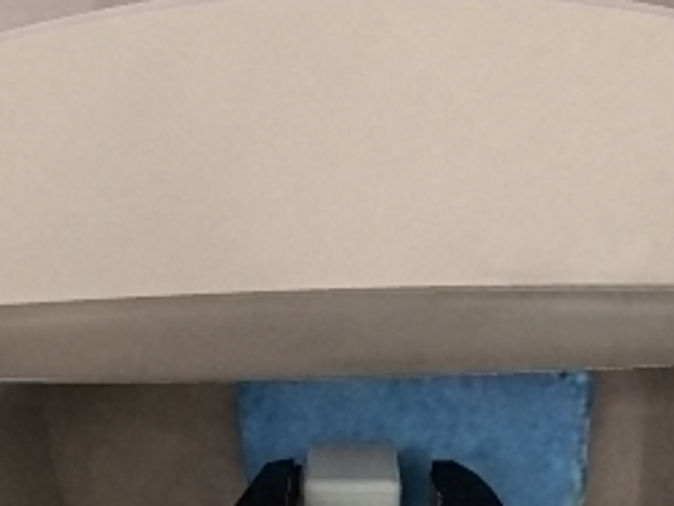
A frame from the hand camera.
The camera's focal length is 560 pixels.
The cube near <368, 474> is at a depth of 13.4 cm.
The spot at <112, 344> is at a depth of 8.6 cm.
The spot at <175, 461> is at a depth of 16.5 cm.
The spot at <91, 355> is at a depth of 8.7 cm.
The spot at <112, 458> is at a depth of 16.5 cm.
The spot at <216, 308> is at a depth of 8.6 cm.
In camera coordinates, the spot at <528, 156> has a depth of 8.4 cm.
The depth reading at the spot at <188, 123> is 8.5 cm.
